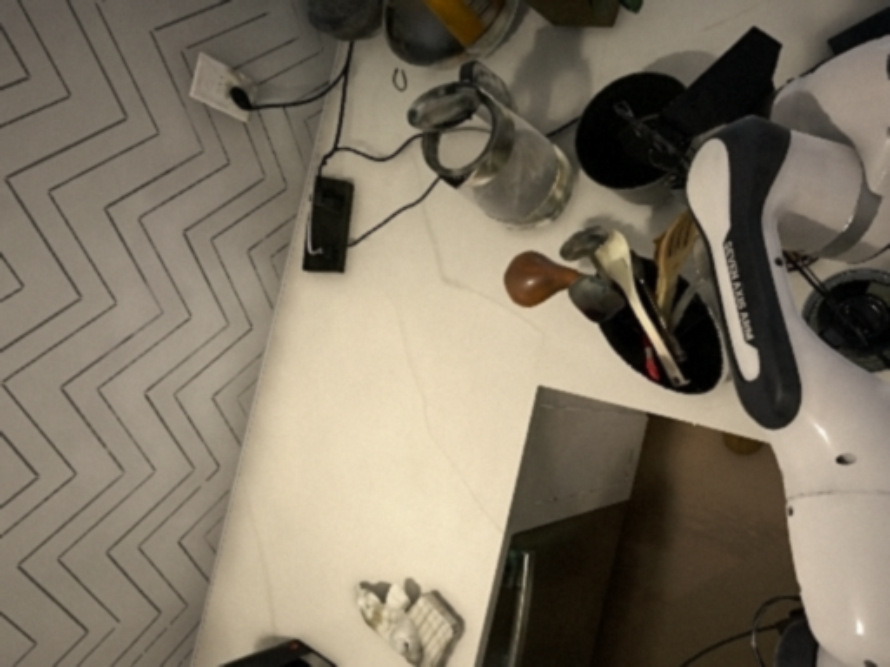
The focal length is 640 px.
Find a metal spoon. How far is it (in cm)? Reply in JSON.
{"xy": [593, 289], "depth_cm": 78.7}
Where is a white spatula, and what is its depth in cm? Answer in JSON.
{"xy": [623, 275], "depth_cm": 83.4}
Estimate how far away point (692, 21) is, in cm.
98.0
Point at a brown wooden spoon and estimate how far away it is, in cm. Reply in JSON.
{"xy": [536, 278], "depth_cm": 83.7}
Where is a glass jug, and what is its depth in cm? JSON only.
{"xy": [499, 186], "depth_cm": 92.3}
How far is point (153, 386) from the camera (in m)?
1.182
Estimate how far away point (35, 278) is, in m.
0.983
